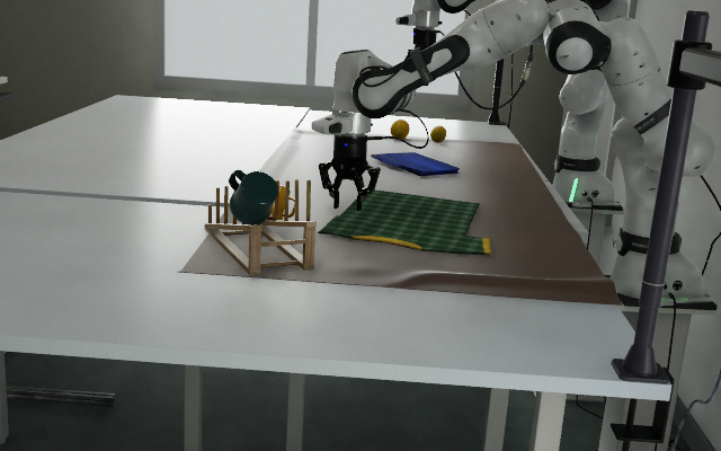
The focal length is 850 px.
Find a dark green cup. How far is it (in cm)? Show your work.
Position in the image: (252, 189)
Edge pixels: (253, 171), (253, 225)
Apparent size = 225 − 171 = 54 px
Physical size ≈ 9.6 cm
Depth = focal length × physical size ÷ apparent size = 850 × 9.6 ÷ 54 = 151.1 cm
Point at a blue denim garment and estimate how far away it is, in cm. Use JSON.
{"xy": [415, 166], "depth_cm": 244.5}
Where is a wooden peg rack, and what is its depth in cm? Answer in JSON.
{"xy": [254, 241], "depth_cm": 150.5}
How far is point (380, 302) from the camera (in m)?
1.44
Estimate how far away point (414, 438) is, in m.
2.47
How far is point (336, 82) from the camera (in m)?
1.85
